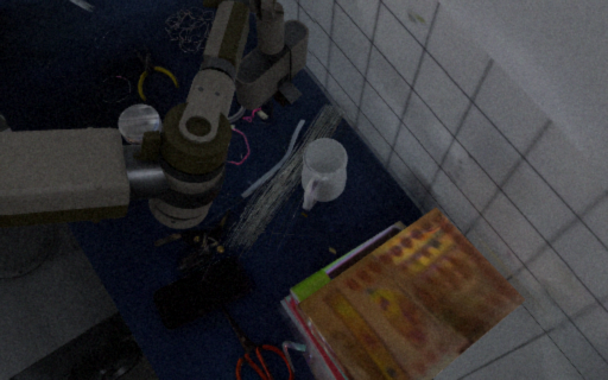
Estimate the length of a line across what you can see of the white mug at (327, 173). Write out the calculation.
True size ≈ 7.9 cm
Endpoints: (301, 173), (346, 173)
Size in the image = 346 - 301 = 45 px
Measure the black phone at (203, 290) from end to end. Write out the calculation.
True size ≈ 16.1 cm
Endpoints: (159, 312), (245, 271)
Size in the image = √((245 - 159)² + (312 - 271)²) = 95 px
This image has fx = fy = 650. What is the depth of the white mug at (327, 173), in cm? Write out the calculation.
Distance from the camera = focal length × true size / size in the image = 650 × 7.9 / 45 = 114.1 cm
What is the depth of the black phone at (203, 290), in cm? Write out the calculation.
Distance from the camera = focal length × true size / size in the image = 650 × 16.1 / 95 = 110.2 cm
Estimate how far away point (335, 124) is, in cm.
126.6
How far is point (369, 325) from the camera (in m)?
1.006
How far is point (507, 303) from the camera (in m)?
1.019
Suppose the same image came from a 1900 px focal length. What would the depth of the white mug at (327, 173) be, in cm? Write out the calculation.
Distance from the camera = focal length × true size / size in the image = 1900 × 7.9 / 45 = 333.6 cm
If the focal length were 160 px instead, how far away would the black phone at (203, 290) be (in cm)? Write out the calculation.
Distance from the camera = focal length × true size / size in the image = 160 × 16.1 / 95 = 27.1 cm
